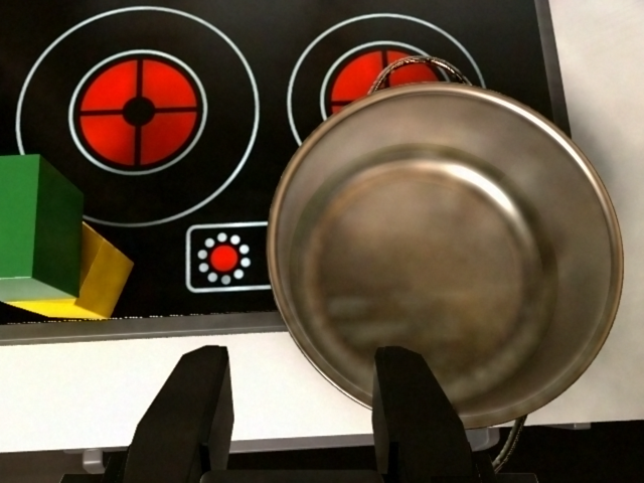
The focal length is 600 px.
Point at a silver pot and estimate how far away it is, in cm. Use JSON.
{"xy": [486, 185], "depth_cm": 26.0}
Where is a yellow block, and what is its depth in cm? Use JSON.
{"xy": [101, 296], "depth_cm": 22.9}
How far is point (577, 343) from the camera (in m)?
0.204
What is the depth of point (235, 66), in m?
0.276
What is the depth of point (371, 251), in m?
0.254
